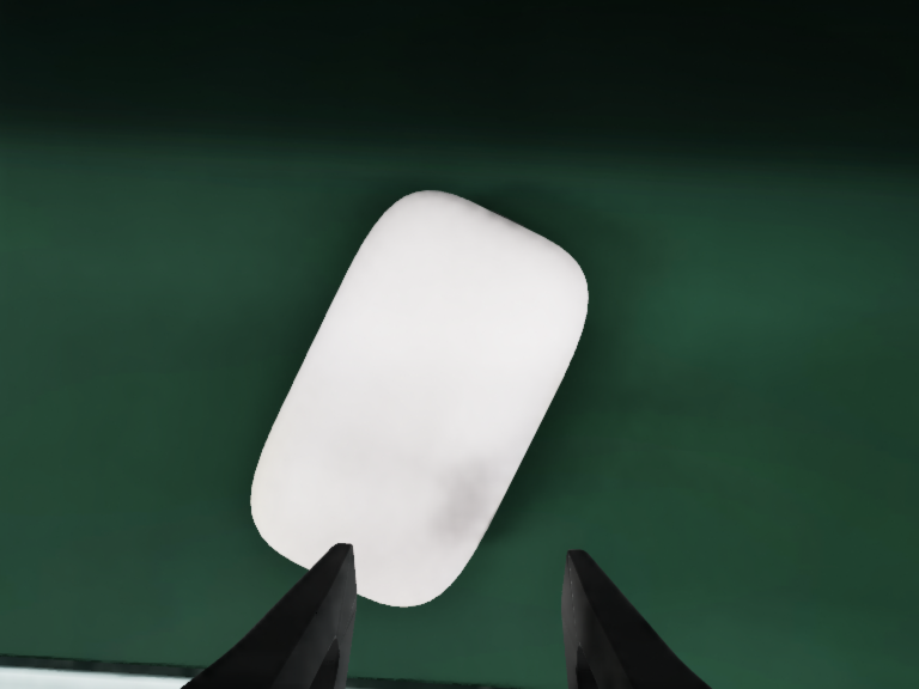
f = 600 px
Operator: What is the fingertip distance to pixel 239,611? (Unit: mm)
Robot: 99 millimetres
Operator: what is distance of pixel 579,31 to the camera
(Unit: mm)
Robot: 166 millimetres
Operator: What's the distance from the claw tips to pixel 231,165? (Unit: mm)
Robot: 128 millimetres
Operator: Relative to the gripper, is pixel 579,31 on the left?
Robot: no
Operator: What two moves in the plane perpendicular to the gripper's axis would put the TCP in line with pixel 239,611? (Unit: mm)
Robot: left 64 millimetres, down 62 millimetres
